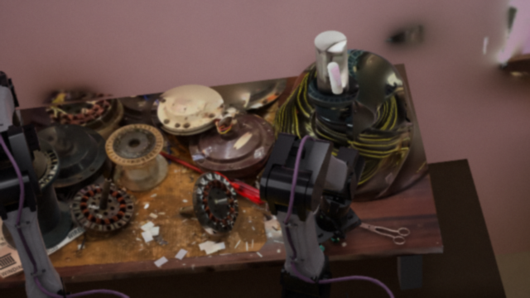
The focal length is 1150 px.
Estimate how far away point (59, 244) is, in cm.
241.5
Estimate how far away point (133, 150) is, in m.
2.48
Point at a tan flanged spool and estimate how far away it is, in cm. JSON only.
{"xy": [129, 154], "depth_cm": 246.9}
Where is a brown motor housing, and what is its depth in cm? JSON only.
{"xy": [228, 141], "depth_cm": 249.8}
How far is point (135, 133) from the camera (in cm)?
251.5
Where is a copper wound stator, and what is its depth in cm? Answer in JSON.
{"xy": [94, 199], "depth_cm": 245.2}
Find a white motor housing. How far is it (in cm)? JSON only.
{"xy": [188, 103], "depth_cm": 255.0}
